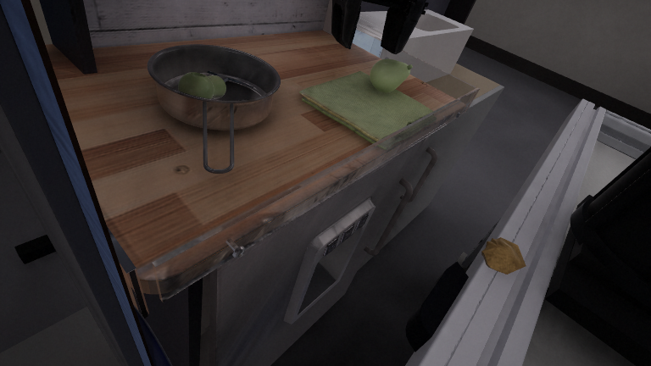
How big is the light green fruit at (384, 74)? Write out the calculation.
Physical span ≈ 3.7 cm
Endpoints: (370, 70), (404, 80)
Span in the image = √((404 − 370)² + (80 − 70)²) = 35 px
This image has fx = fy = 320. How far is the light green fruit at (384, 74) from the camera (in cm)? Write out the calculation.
Distance from the camera = focal length × physical span ÷ span in the image = 320 × 3.7 ÷ 35 = 33.8 cm
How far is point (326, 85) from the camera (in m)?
0.332
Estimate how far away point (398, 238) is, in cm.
93.9
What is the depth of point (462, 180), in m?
1.254
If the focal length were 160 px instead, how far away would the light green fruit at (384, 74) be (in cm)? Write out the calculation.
Distance from the camera = focal length × physical span ÷ span in the image = 160 × 3.7 ÷ 35 = 16.9 cm
